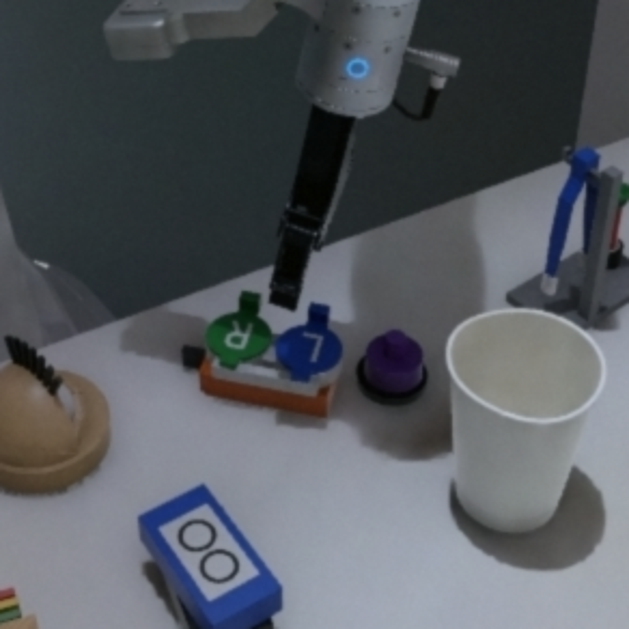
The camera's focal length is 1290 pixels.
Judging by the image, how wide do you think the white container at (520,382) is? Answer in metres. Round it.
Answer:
0.08 m
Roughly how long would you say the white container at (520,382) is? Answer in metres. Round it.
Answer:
0.13 m
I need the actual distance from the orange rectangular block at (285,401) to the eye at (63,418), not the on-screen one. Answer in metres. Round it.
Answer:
0.15 m
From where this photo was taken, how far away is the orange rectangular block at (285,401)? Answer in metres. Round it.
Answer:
0.84 m
